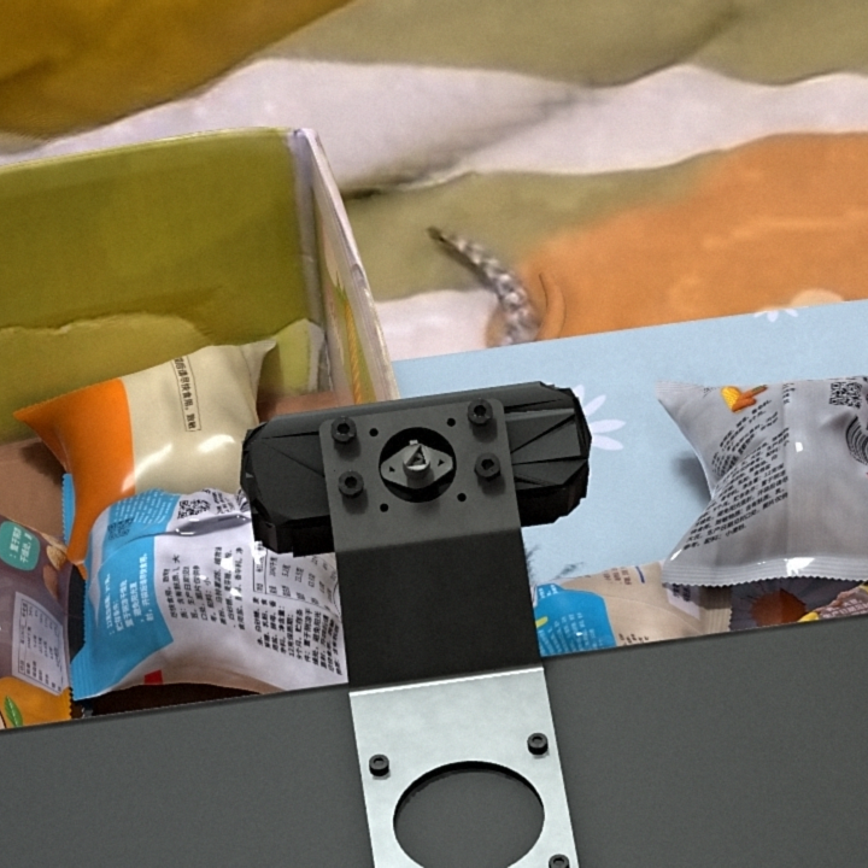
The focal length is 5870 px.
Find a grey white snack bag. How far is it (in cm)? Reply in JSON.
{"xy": [820, 517], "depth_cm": 225.6}
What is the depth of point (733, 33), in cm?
280.7
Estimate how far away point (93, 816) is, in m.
1.552
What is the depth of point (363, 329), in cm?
224.8
